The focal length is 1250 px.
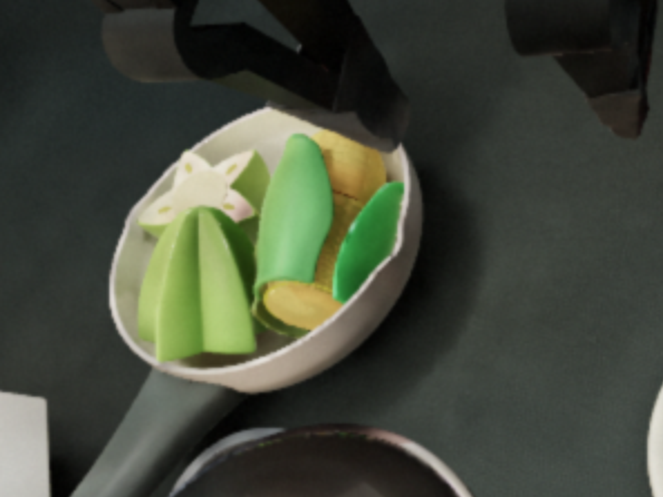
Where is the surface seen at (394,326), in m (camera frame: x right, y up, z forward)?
(0.021, -0.027, 0.426)

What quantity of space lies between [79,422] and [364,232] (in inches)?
5.34

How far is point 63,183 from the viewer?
0.560 meters

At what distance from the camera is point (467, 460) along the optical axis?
382mm

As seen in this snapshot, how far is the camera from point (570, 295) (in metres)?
0.399

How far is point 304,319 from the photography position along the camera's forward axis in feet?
1.375

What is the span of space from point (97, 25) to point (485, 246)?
0.925 feet

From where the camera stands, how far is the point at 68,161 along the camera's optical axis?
0.569 meters

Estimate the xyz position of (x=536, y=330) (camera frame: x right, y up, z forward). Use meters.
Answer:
(0.066, -0.027, 0.398)

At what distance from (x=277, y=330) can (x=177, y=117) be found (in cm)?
15.9

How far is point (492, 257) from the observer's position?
1.390 ft

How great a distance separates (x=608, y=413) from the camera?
36.8cm

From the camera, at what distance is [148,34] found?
24.9 centimetres
